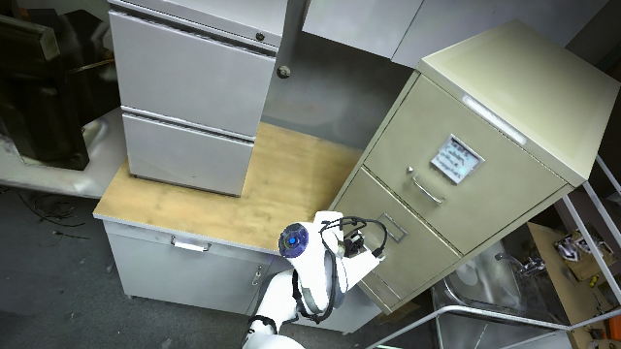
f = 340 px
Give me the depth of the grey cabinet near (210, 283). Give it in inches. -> ~58.6 inches
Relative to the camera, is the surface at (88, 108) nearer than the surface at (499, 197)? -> no
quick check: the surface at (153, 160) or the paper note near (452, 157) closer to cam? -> the paper note near (452, 157)
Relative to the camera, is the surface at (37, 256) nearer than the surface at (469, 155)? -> no
